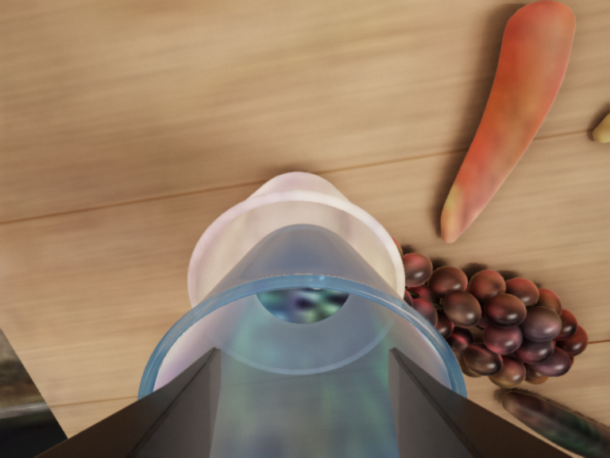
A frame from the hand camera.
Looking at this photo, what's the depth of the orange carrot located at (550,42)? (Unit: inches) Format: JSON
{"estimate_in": 6.9}

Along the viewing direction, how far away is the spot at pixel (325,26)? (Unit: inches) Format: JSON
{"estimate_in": 7.8}

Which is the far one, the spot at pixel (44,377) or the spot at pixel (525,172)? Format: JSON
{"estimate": "spot at pixel (44,377)"}

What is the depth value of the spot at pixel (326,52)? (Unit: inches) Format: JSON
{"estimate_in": 8.0}

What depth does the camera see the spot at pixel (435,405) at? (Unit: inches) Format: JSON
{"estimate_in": 3.3}

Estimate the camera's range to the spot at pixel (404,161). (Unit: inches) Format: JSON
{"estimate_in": 8.9}

